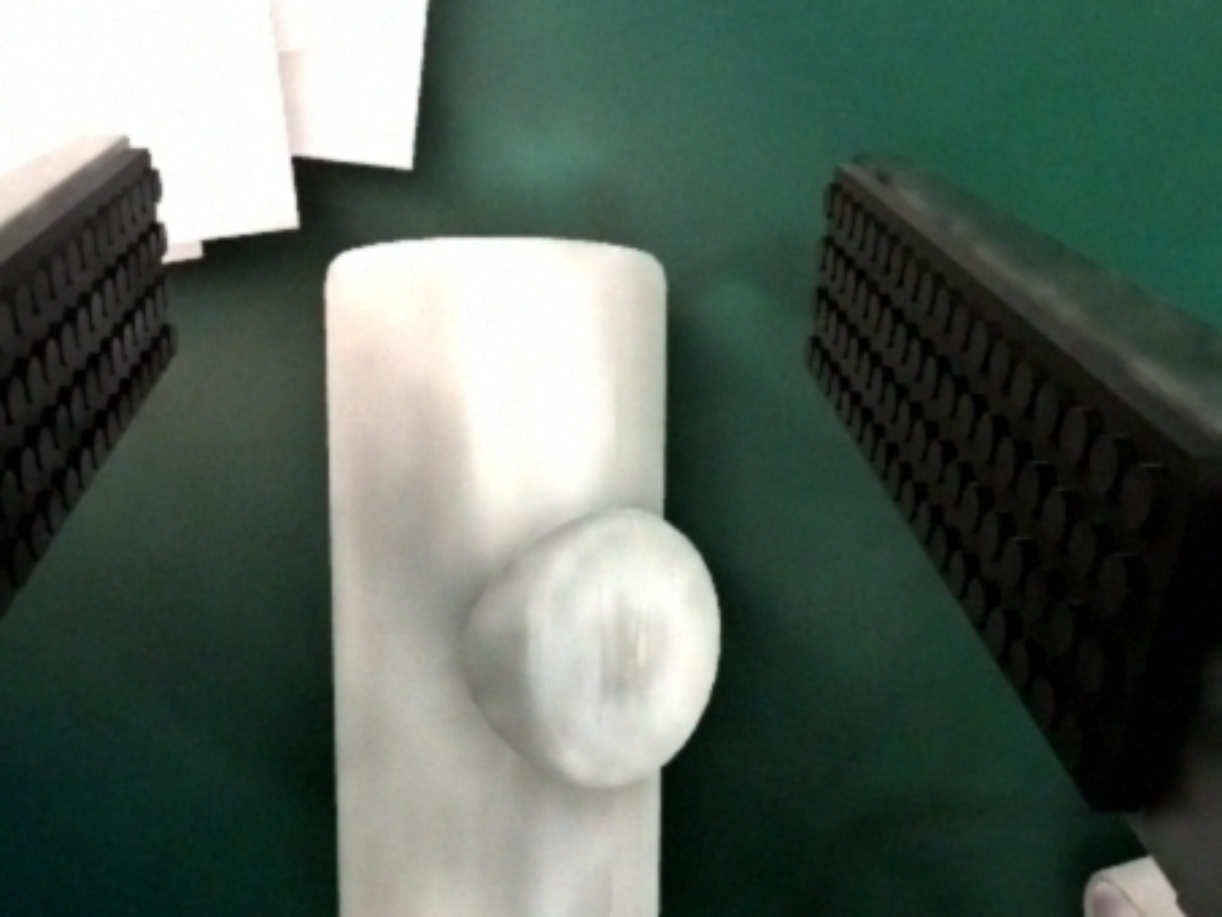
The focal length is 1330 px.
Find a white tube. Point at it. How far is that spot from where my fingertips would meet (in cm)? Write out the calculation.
Where the fingertips would meet: at (494, 253), depth ≈ 13.1 cm
White tube: at (513, 370), depth ≈ 15.6 cm
Ahead = object depth - fingertip depth = 15.6 - 13.1 = 2.5 cm
Right of the fingertips ≈ 0.2 cm
Down from the fingertips ≈ 0.7 cm
Distance = sqrt(ahead^2 + right^2 + down^2) = sqrt(2.5^2 + 0.2^2 + 0.7^2) = 2.6 cm
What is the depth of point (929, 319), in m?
0.097
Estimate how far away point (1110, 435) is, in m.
0.067
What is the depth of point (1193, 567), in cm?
6.2
